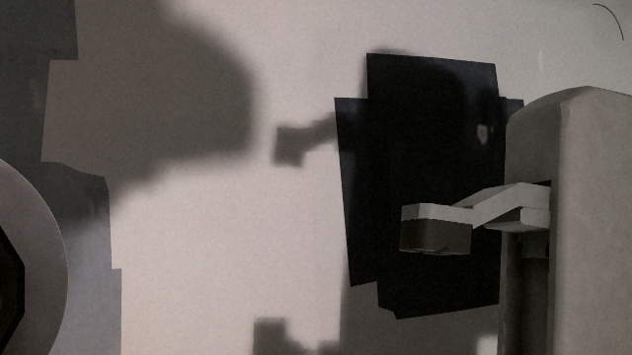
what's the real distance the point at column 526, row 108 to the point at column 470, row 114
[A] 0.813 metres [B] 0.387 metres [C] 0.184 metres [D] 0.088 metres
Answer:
[C] 0.184 metres
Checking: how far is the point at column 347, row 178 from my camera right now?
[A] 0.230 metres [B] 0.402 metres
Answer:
[B] 0.402 metres
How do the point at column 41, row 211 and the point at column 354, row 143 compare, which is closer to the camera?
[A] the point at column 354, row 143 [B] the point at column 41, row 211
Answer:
[B] the point at column 41, row 211
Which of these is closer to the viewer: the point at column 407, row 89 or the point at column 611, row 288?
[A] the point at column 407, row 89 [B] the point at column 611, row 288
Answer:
[B] the point at column 611, row 288
